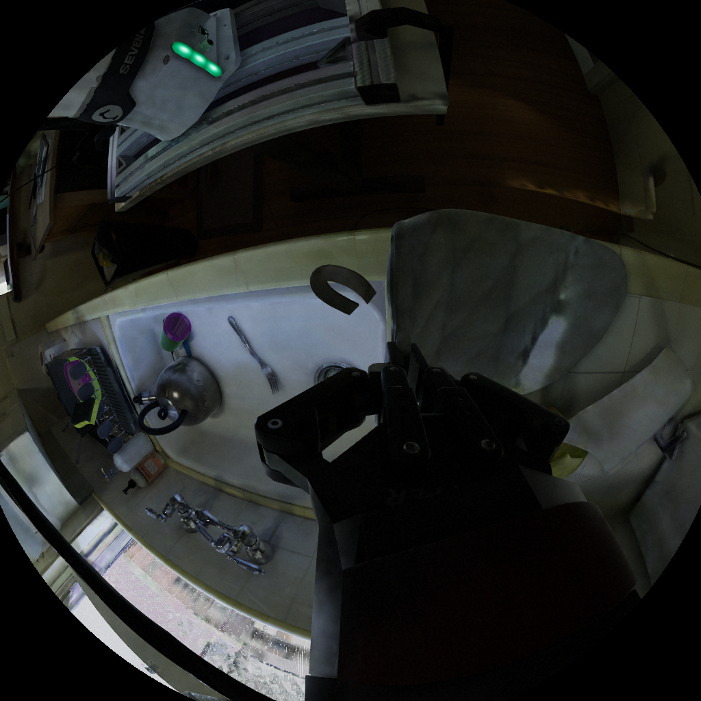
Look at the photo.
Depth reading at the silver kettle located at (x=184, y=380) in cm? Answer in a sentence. The silver kettle located at (x=184, y=380) lies at roughly 57.3 cm from the camera.
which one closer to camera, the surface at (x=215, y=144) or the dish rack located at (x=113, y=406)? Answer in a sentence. Between the surface at (x=215, y=144) and the dish rack located at (x=113, y=406), the one more in the foreground is the surface at (x=215, y=144).
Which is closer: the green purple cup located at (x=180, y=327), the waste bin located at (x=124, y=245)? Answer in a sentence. Comparing the green purple cup located at (x=180, y=327) and the waste bin located at (x=124, y=245), the smaller distance from the camera belongs to the green purple cup.
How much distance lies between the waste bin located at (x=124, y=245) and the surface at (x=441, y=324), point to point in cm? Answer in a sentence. Going straight from the waste bin located at (x=124, y=245) to the surface at (x=441, y=324) covers 130.7 cm.
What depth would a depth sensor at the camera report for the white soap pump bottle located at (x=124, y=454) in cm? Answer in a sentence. The depth at the white soap pump bottle located at (x=124, y=454) is 53.2 cm.
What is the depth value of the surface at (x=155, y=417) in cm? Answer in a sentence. The estimated depth of the surface at (x=155, y=417) from the camera is 63.2 cm.
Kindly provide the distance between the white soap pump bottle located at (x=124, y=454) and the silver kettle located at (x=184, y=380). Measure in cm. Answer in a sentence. The segment joining the white soap pump bottle located at (x=124, y=454) and the silver kettle located at (x=184, y=380) has a length of 33.8 cm.
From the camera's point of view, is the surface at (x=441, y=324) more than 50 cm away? No
